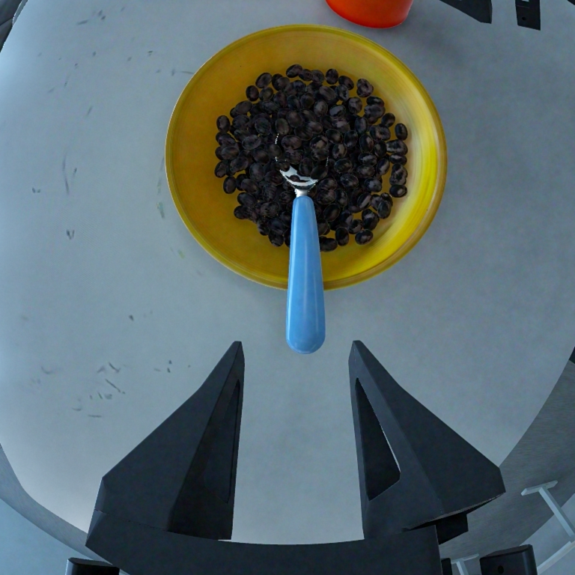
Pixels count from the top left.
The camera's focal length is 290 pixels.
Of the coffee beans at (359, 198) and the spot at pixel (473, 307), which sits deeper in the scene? The spot at pixel (473, 307)
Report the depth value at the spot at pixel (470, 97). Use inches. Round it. ~6 in
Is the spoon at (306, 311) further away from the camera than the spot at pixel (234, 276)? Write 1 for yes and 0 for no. 0
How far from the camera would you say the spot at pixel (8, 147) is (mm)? ~166 mm
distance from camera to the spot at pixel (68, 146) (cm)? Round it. ~17 cm
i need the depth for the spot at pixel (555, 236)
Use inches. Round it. ~7 in
